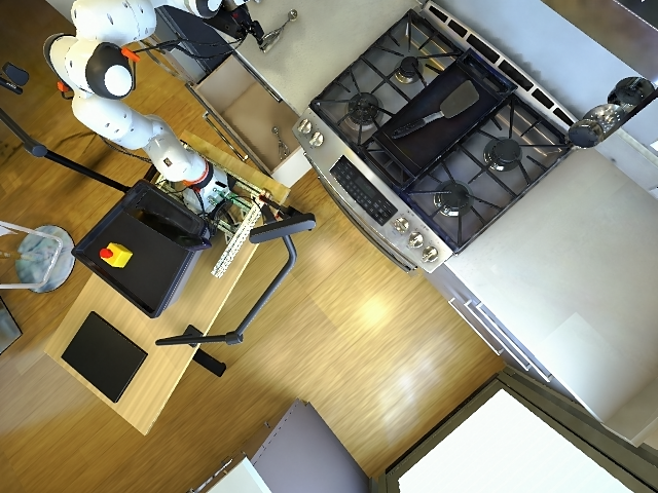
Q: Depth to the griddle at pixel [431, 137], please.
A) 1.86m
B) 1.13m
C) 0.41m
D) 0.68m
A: B)
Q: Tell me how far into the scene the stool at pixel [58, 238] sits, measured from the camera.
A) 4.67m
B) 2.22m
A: B)
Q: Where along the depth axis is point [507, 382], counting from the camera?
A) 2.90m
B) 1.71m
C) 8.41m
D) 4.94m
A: B)
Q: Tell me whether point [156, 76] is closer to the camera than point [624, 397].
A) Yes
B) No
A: B)
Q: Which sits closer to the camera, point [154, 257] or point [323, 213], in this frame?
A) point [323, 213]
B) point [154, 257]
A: B)
